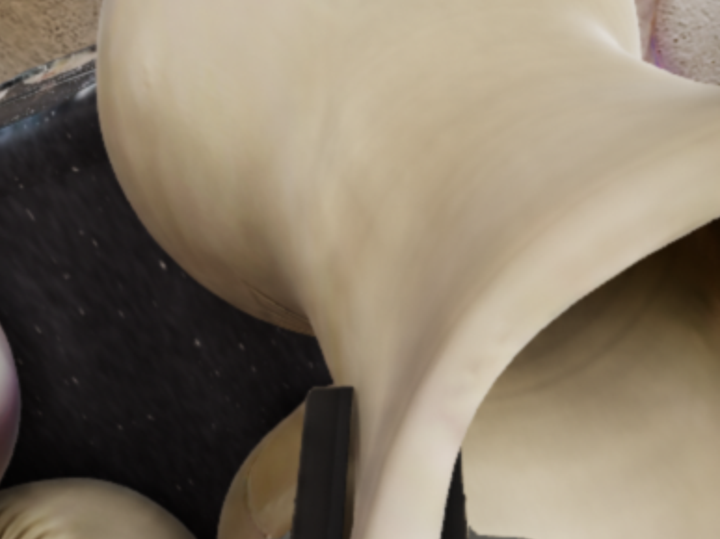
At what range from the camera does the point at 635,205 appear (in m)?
0.078

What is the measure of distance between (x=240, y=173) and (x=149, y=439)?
303 millimetres

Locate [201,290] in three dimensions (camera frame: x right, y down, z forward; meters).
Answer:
(-0.077, 0.010, 0.408)

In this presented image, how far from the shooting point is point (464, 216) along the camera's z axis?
0.102 m

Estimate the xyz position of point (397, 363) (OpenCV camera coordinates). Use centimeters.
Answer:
(0.5, 1.2, 10.1)

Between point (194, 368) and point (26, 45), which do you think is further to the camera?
point (26, 45)

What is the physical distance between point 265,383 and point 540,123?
350mm

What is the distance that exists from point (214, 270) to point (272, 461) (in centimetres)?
16.3

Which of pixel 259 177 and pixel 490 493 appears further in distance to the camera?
pixel 259 177

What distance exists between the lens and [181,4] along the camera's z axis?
0.647 feet

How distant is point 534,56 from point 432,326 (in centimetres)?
6.9

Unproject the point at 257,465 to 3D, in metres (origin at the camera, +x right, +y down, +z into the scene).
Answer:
(-0.046, 0.088, 0.373)

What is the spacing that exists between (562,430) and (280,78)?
0.099 metres

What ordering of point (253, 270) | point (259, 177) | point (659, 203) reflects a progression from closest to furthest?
1. point (659, 203)
2. point (259, 177)
3. point (253, 270)

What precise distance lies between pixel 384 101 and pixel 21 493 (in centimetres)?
35.2

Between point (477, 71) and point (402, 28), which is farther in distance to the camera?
point (402, 28)

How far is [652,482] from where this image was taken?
16.9 centimetres

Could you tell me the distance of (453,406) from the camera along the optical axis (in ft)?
0.276

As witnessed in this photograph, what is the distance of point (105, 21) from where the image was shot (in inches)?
8.79

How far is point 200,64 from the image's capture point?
0.194 metres

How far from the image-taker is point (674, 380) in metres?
0.176

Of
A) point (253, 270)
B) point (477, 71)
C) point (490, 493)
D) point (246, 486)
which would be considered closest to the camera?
point (477, 71)

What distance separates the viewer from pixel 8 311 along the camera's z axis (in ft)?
1.349
